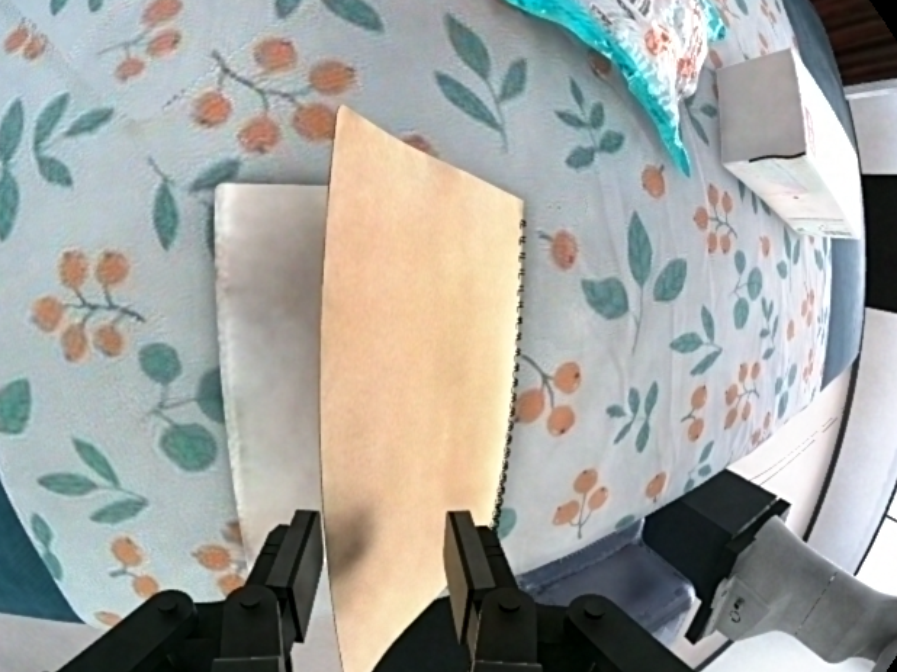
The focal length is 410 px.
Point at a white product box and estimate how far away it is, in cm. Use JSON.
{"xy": [791, 158], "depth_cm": 16.7}
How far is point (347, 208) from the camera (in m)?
0.09
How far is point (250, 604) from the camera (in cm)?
7.1
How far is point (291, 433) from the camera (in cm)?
19.2
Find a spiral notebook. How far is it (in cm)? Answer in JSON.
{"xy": [378, 270], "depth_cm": 10.7}
